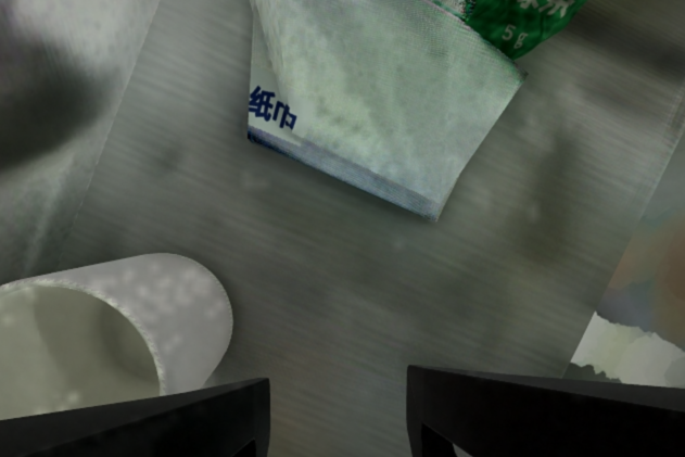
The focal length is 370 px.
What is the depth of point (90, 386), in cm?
19.0
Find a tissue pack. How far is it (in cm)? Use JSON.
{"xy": [395, 83], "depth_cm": 18.2}
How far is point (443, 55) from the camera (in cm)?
17.7
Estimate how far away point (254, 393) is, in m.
0.068
